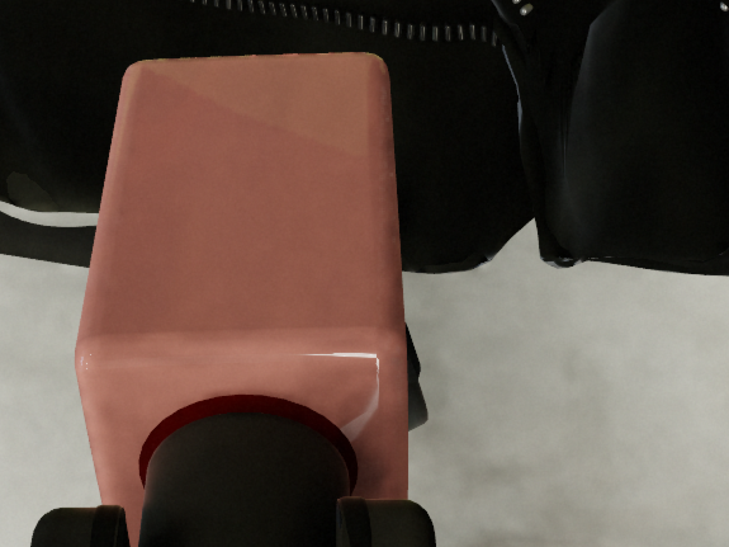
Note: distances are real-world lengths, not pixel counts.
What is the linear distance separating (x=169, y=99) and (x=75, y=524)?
51 mm

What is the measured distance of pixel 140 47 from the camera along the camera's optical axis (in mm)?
283

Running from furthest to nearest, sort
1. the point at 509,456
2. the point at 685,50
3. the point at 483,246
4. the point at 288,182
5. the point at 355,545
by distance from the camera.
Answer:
the point at 509,456, the point at 483,246, the point at 685,50, the point at 288,182, the point at 355,545

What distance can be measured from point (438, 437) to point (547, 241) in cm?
21.3

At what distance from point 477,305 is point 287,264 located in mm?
300

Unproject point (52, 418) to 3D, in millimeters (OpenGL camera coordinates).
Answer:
(-94, -43, -453)

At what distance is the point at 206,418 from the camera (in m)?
0.12

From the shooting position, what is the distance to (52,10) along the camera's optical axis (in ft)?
0.93

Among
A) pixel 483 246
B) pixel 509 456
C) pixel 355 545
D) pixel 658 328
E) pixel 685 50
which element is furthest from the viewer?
pixel 509 456

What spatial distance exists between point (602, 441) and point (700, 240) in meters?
0.25

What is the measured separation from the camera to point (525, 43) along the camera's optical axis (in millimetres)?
263

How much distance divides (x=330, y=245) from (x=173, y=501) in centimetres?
2.6

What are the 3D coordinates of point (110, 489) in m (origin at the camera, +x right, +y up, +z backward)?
(-0.022, -0.018, -0.129)

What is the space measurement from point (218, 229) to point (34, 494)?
36.6 centimetres

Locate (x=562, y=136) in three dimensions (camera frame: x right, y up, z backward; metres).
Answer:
(0.033, 0.023, -0.252)

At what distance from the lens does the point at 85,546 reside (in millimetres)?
106

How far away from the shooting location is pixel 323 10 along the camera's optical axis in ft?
0.90

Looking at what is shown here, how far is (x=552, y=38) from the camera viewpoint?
25.6 centimetres

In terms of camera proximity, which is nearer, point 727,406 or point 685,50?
point 685,50

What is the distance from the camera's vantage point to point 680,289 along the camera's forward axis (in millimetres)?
417

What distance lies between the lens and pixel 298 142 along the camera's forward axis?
139mm

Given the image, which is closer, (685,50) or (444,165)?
(685,50)

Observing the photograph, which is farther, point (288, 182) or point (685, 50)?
point (685, 50)
